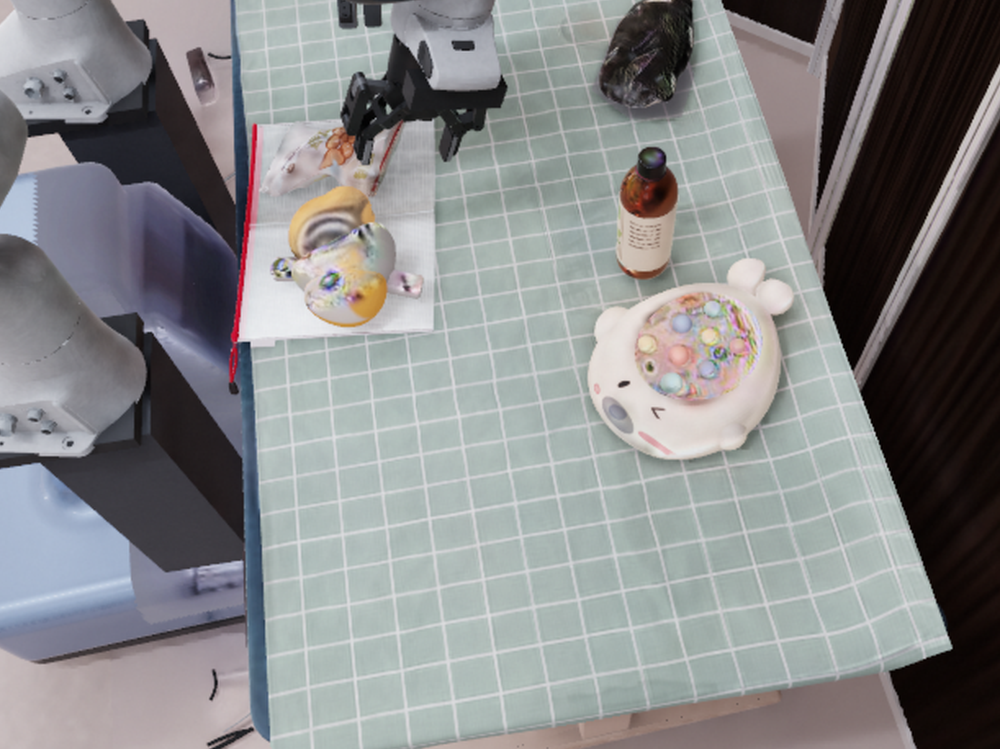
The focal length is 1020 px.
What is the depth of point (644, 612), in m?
1.054
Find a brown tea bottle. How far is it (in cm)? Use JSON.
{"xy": [647, 210], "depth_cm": 111.1}
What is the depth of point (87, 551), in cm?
158.7
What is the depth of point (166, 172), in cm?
151.1
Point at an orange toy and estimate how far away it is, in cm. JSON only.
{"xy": [336, 269], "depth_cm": 115.5}
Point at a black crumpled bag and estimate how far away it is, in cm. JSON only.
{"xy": [644, 74], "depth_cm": 134.7}
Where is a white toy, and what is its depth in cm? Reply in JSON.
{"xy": [653, 365], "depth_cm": 112.5}
